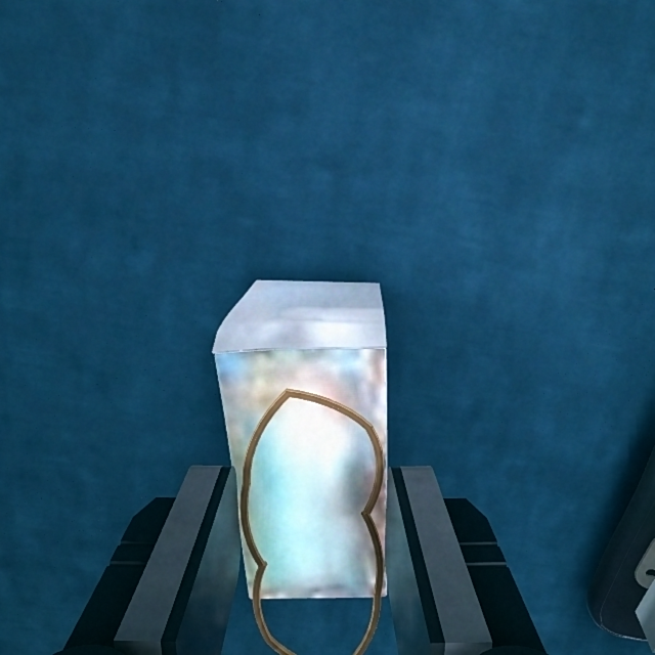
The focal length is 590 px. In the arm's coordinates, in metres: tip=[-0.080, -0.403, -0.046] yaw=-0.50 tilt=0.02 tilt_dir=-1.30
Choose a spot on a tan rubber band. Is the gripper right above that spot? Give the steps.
Tan rubber band: pixel (369, 635)
Going straight down, the gripper lands at: (311, 475)
Offset right in the picture: about 0.011 m
Offset up in the picture: about -0.026 m
Picture right, in the arm's axes = (cos(yaw), sin(yaw)) = (cos(-0.50), sin(-0.50)) = (0.878, -0.479)
Picture up, in the arm's axes = (-sin(yaw), cos(yaw)) = (0.479, 0.878)
Move = offset right * picture right + offset up * picture up = 0.011 * (0.878, -0.479) + (-0.026) * (0.479, 0.878) = (-0.003, -0.028) m
Goal = tip + move = (-0.080, -0.403) + (-0.003, -0.028) = (-0.083, -0.431) m
Distance to move = sqrt((-0.003)^2 + (-0.028)^2) = 0.028 m
Lined up (within 0.02 m)? 0.028 >= 0.02, so no
